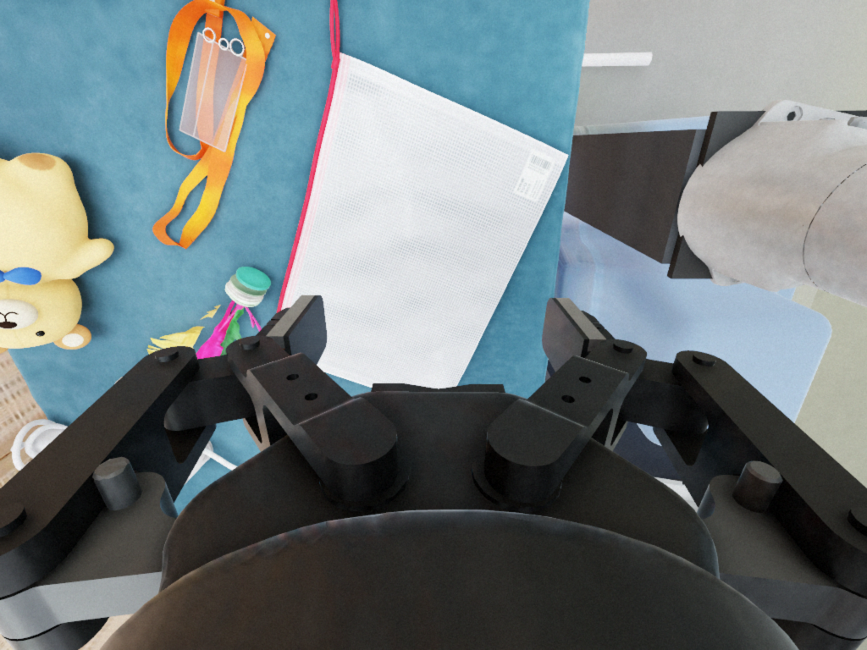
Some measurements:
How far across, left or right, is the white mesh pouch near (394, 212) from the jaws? 4.2cm left.
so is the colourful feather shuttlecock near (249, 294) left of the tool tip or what Yes.
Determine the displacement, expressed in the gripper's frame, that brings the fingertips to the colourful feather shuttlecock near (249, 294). 20.3cm left, then 8.9cm down, then 25.8cm forward.
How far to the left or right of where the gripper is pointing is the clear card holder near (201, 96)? 22.2cm left.
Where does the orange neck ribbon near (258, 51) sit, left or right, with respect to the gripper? Left.
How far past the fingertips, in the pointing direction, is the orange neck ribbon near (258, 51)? 28.6cm.
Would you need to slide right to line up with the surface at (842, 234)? Yes.
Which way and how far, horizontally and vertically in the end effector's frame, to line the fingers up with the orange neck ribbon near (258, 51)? 16.0cm left, then 14.0cm up.
